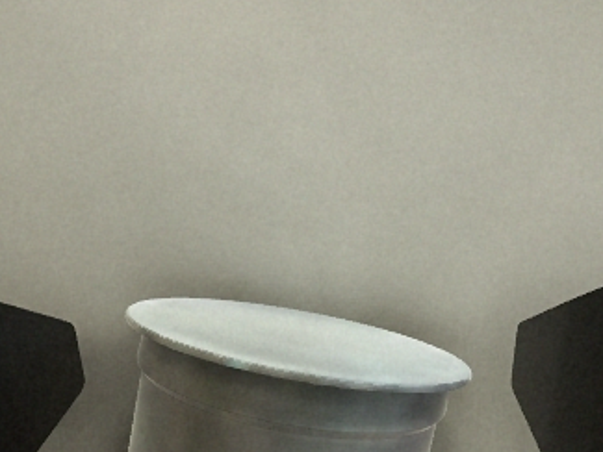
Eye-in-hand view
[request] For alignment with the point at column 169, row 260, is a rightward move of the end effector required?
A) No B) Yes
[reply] A
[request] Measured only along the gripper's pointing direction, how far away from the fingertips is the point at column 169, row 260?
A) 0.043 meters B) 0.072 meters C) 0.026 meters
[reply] C
